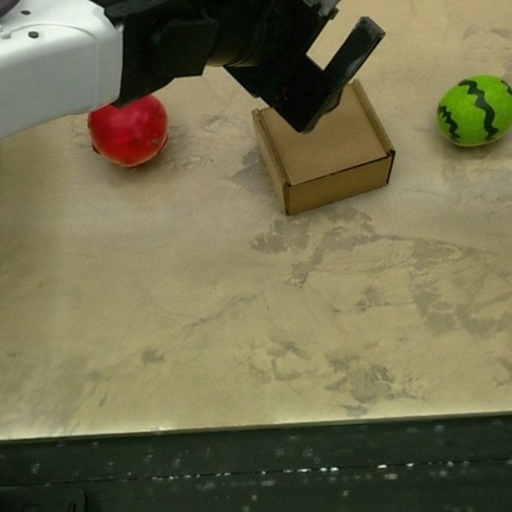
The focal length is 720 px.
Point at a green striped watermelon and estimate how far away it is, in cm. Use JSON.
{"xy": [494, 108], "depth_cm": 73.0}
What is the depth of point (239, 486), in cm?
62.4
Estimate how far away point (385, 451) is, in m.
0.644
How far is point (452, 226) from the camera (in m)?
0.737
